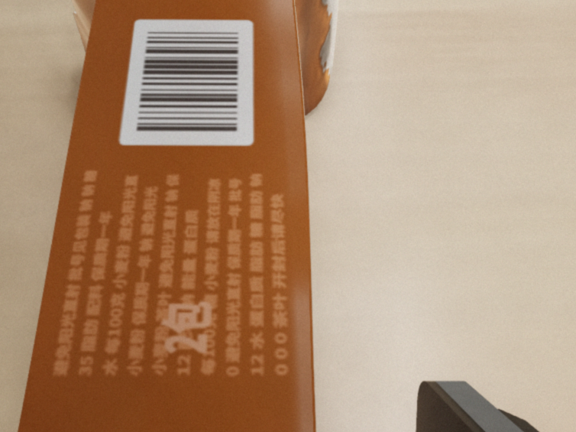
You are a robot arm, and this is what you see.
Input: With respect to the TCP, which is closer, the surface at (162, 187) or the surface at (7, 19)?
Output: the surface at (162, 187)
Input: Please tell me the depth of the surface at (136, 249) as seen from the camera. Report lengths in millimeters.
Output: 109mm
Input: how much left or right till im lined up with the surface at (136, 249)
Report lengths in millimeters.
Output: 12mm left
